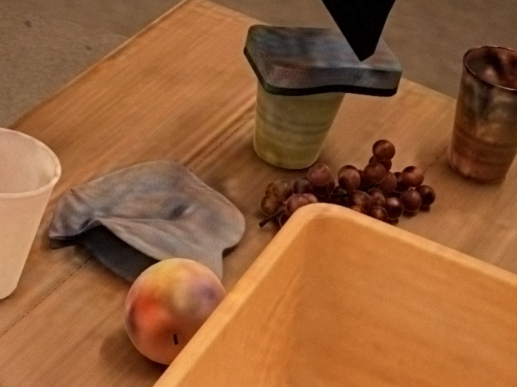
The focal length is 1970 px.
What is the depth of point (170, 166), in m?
1.56
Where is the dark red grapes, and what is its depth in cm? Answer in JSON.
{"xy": [369, 190], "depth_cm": 157.7}
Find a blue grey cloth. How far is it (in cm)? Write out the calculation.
Position in the image: (149, 199)
Opposite edges: (72, 188), (225, 253)
Span in the image = sqrt((225 - 72)^2 + (253 - 188)^2) = 166 px
Actual span ≈ 12.9 cm
Depth = focal length * actual span / span in the image = 1970 * 12.9 / 166 = 153.1 cm
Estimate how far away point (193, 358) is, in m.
1.16
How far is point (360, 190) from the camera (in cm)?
158.8
